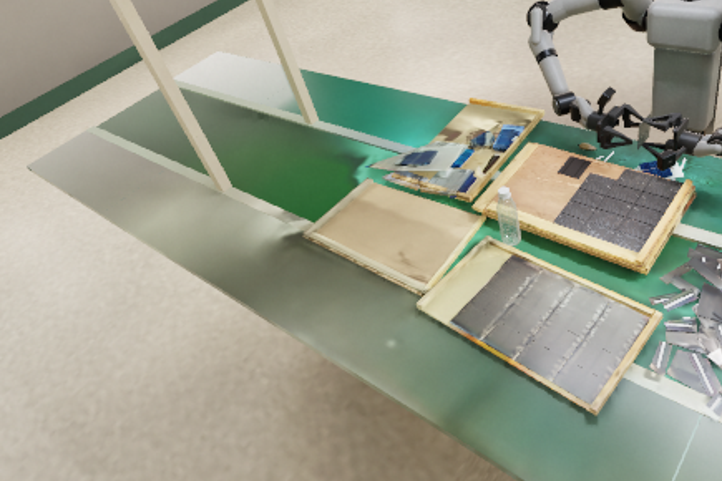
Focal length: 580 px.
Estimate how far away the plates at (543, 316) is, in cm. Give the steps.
True size ~ 37.4 cm
Edge pixels: (486, 283), (620, 361)
Size in pixels = sqrt((620 - 486)**2 + (361 - 283)**2) = 155 px
Depth = focal length * true size / size in pixels = 580 * 37.4 / 155 = 139.9 cm
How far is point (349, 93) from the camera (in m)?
2.410
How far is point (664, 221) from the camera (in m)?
1.423
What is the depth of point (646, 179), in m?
1.554
